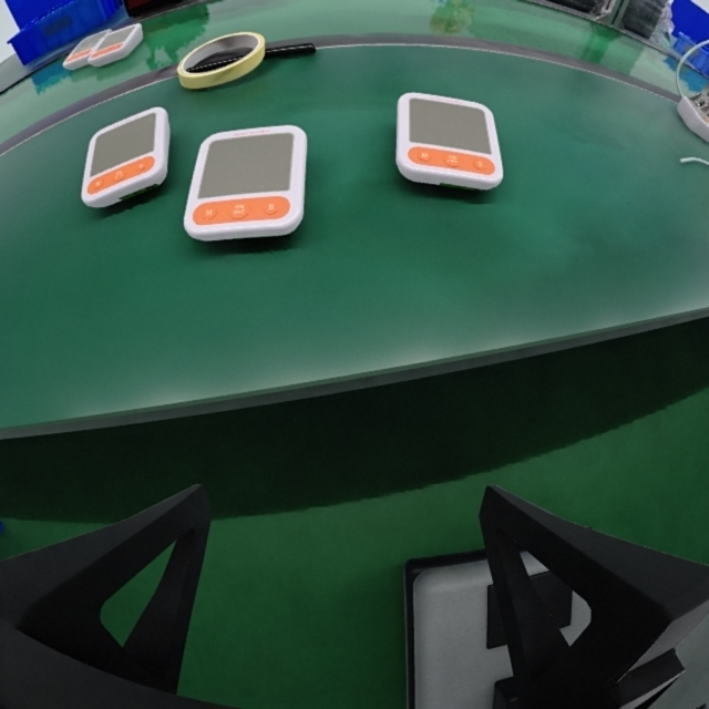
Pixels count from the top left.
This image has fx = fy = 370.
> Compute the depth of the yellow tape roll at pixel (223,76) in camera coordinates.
0.252 metres
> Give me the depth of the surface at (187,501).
0.091 metres
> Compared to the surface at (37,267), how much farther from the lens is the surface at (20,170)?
0.041 metres
